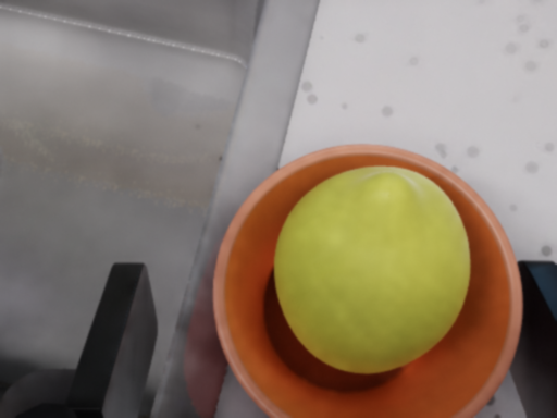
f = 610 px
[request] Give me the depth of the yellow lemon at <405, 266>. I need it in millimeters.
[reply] It's 100 millimeters away.
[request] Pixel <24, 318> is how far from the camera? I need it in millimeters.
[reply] That's 218 millimeters.
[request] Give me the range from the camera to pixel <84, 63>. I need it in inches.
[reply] 9.5 inches from the camera.
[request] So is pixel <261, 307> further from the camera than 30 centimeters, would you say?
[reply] no
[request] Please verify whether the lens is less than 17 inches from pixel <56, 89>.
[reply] yes
